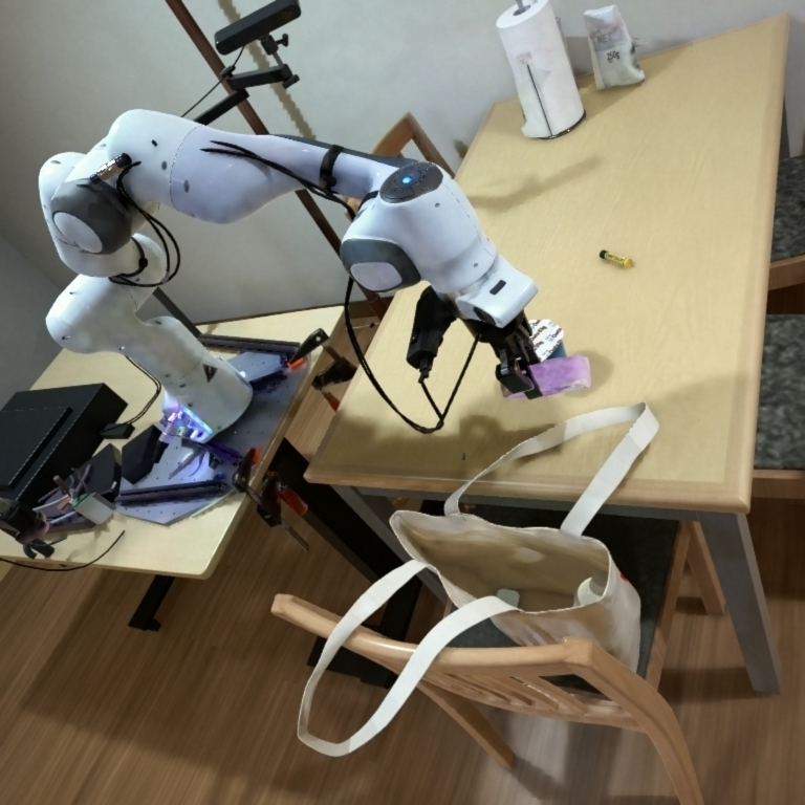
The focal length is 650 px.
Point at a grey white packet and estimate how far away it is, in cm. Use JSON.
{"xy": [616, 63], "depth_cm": 158.5}
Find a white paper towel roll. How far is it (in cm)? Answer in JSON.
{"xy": [543, 46], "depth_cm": 147.3}
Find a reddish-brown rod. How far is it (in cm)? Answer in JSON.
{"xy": [197, 34], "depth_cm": 185.5}
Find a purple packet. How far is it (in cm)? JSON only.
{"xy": [552, 379], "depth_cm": 89.6}
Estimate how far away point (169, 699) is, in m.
2.06
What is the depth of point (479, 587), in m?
1.22
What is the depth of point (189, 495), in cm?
129.4
